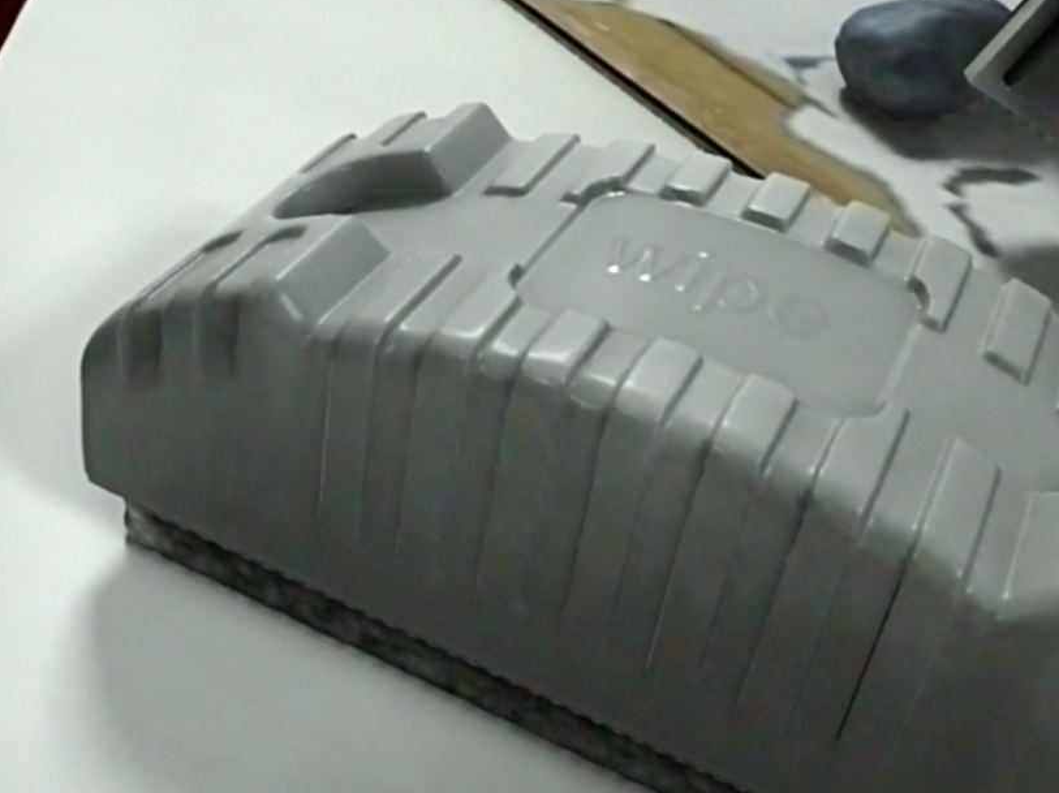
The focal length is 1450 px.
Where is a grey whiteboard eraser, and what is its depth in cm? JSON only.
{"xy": [767, 376], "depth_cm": 14.9}
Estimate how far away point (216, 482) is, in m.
0.174
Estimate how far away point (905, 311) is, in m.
0.163
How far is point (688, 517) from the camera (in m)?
0.143
